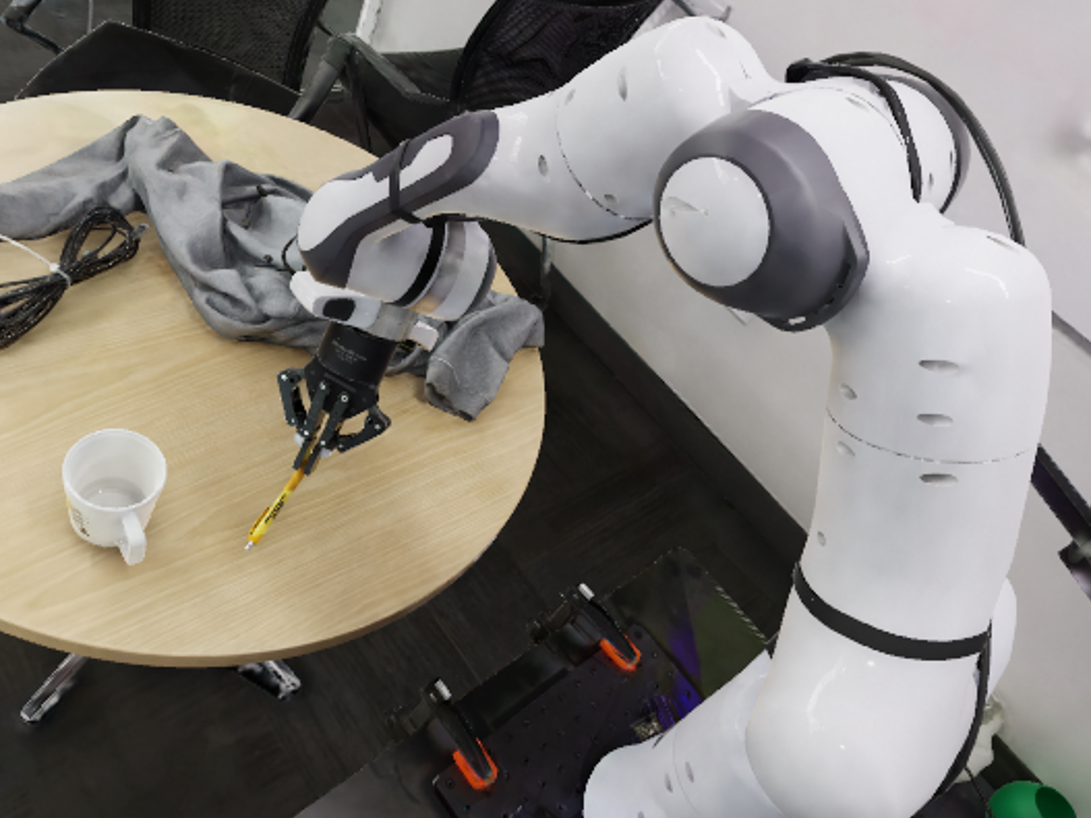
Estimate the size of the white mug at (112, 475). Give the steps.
Real size ≈ 11.6 cm
Endpoints: (93, 544), (126, 430)
Apparent size = √((126 - 93)² + (544 - 430)²) = 119 px
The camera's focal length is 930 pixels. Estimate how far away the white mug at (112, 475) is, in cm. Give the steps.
Depth = focal length · real size / apparent size = 930 · 11.6 / 119 = 90.7 cm
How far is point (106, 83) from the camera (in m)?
1.83
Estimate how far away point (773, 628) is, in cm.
212.4
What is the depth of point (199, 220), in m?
1.18
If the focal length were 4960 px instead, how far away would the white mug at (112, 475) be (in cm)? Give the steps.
Depth = focal length · real size / apparent size = 4960 · 11.6 / 119 = 483.5 cm
